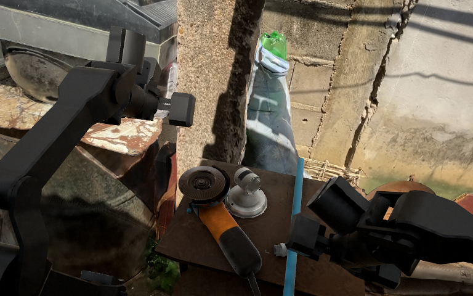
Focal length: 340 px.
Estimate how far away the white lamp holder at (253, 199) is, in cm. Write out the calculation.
True size ~ 10.1 cm
Opposite edges: (231, 188), (267, 202)
Size in pixels = sqrt((267 - 231)**2 + (202 - 188)**2) = 39 px
Distance = focal length * true size / size in pixels = 340 * 10.1 / 39 = 88.1 cm
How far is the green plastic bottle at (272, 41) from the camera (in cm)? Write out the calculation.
True size ~ 9.5 cm
Opposite edges: (261, 35), (286, 48)
Size in pixels = sqrt((286 - 261)**2 + (48 - 35)**2) = 28 px
Distance = focal length * true size / size in pixels = 340 * 9.5 / 28 = 115.4 cm
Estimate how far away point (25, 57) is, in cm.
92.1
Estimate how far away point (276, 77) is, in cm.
115.7
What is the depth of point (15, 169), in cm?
33.9
